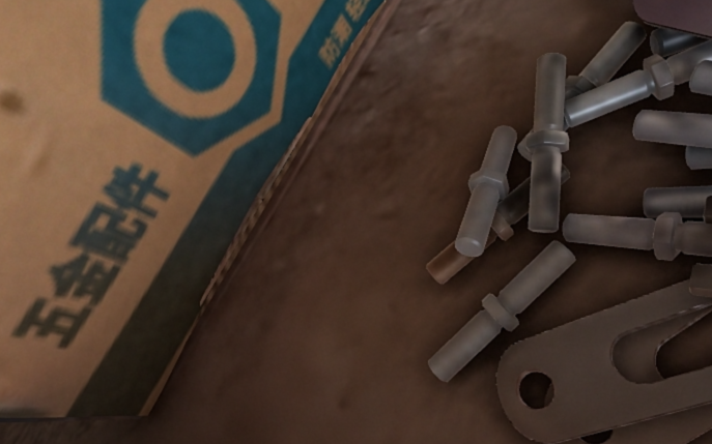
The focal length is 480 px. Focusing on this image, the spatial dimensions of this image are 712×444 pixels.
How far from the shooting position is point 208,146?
17.7cm

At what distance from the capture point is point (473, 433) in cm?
13.0

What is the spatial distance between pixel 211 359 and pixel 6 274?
81 mm

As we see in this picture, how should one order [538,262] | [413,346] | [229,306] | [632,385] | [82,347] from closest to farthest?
[632,385]
[538,262]
[413,346]
[82,347]
[229,306]

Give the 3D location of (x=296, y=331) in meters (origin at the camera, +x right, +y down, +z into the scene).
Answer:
(-0.022, 0.041, 0.179)

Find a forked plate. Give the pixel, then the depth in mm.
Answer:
(609, 397), 110 mm

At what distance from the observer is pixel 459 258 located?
5.63 inches

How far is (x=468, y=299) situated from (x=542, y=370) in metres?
0.032

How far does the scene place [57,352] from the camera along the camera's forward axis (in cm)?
16.5

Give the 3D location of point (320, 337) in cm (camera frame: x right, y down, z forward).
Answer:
(-1.2, 4.2, 17.2)

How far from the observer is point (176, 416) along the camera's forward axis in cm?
19.6

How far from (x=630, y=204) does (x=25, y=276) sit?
179mm

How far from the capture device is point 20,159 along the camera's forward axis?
13.7cm

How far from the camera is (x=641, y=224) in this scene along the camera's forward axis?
0.117 meters

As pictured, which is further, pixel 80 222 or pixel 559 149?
pixel 80 222

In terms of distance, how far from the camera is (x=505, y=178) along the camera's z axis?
139mm

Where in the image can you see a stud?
(643, 232)

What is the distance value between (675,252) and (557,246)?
2.7 centimetres

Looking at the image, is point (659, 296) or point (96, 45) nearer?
point (659, 296)
